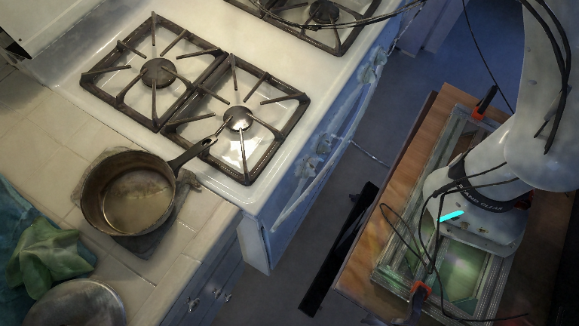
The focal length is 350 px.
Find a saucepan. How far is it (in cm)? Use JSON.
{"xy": [142, 186], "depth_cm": 67.3}
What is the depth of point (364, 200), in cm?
154.8
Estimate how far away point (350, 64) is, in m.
0.84
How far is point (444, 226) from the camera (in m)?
0.72
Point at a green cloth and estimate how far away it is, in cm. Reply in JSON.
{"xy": [34, 253], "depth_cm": 55.2}
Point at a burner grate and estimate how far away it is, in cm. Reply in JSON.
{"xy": [338, 50], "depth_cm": 84.9}
